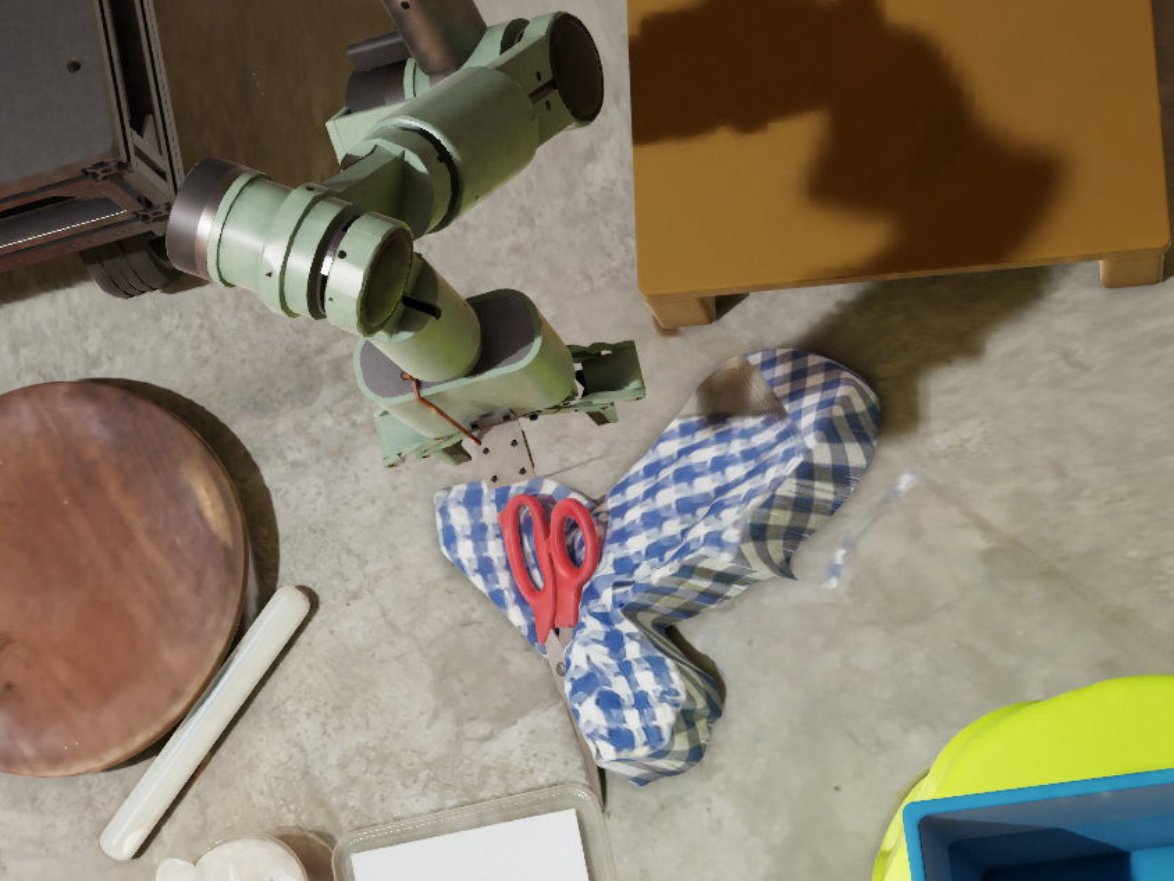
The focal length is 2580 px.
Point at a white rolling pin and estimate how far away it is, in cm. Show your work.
Location: (273, 624)
Endpoints: (109, 855), (299, 591)
Apparent span = sqrt((299 - 109)**2 + (855 - 591)**2) = 325 px
True span ~ 22.7 cm
Distance from the camera = focal length * true span / apparent span = 2580 * 22.7 / 325 = 180.2 cm
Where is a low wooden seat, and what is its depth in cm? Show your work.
Location: (945, 9)
Endpoints: (631, 119), (1157, 72)
Apparent span = sqrt((1157 - 631)**2 + (119 - 72)**2) = 528 px
True span ~ 34.2 cm
Distance from the camera = focal length * true span / apparent span = 2580 * 34.2 / 528 = 167.1 cm
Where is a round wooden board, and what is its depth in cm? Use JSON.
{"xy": [63, 560], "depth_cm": 182.4}
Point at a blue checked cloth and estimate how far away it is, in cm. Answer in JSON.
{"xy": [761, 448], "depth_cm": 172.2}
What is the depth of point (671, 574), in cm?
170.3
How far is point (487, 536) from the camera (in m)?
1.797
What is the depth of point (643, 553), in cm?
172.7
